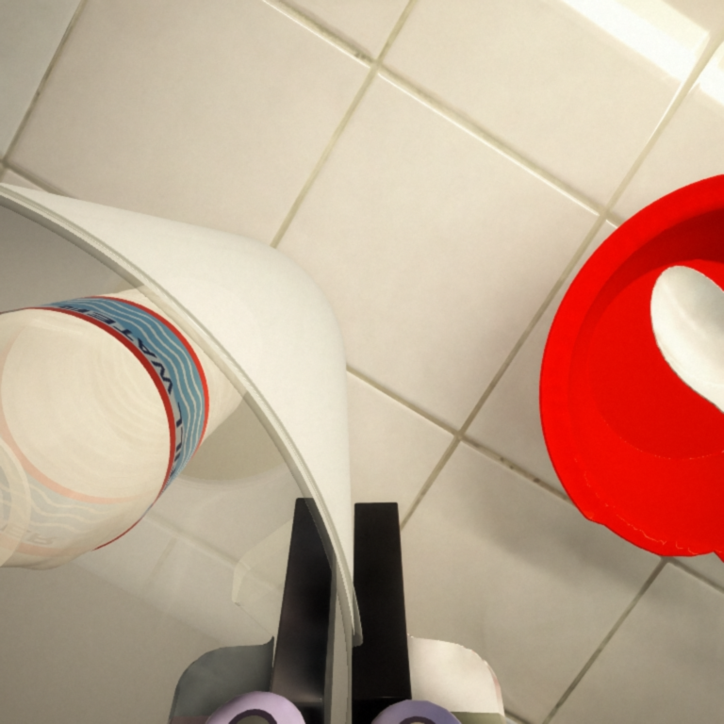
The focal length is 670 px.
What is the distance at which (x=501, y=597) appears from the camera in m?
0.310

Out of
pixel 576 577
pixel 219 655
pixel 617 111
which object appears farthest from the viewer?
pixel 576 577

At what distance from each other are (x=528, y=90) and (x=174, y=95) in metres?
0.142

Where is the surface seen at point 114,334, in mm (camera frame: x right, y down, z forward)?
(-53, -6, 144)

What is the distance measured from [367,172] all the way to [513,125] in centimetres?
6.2

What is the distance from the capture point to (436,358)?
0.952 feet

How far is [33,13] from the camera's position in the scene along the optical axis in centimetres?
26.6

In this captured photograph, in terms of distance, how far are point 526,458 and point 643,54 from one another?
173mm

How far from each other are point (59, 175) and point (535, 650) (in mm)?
298

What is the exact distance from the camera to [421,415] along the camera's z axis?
29.5cm

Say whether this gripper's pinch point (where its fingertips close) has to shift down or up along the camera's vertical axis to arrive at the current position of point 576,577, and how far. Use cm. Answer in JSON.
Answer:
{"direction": "down", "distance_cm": 6.6}

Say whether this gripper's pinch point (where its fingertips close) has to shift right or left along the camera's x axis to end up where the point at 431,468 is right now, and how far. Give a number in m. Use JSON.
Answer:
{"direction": "right", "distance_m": 0.034}

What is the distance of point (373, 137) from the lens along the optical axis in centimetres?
27.4

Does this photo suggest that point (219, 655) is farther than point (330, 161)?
No

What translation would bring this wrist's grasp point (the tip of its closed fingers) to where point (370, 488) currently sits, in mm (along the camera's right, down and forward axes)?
(7, 24, 183)

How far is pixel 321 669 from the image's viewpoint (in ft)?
0.274

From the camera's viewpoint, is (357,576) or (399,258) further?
(399,258)

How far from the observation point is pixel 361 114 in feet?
0.895

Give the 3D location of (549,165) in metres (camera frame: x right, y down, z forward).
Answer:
(0.077, -0.081, 0.276)

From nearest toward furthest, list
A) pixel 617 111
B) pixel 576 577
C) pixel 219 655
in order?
pixel 219 655 → pixel 617 111 → pixel 576 577

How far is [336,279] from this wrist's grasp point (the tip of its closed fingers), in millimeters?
180

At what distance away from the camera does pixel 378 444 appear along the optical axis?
0.975ft

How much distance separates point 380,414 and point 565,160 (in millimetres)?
131

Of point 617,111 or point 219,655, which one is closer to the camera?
point 219,655

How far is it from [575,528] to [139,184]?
0.241 m

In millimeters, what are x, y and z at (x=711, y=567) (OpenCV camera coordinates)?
(159, 94, 307)

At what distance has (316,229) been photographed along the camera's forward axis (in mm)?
281
